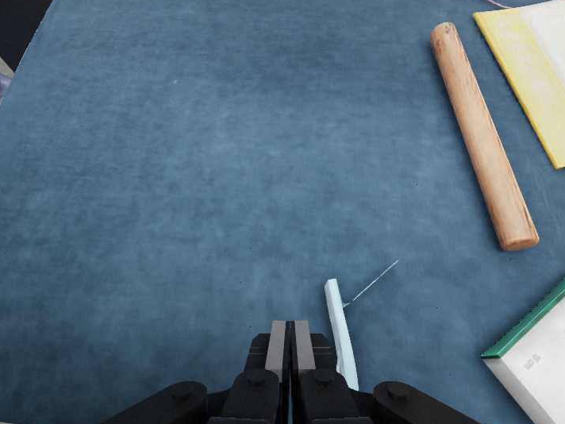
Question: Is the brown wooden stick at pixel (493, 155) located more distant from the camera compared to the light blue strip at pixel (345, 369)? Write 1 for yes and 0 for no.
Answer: 1

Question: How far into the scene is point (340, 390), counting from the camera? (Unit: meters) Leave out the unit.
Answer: 0.085

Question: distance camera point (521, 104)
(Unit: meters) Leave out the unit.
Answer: 0.335

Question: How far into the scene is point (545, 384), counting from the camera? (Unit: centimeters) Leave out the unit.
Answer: 20.8

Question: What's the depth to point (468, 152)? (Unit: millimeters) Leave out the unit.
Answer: 304

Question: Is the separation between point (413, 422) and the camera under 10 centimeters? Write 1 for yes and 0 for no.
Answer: 1

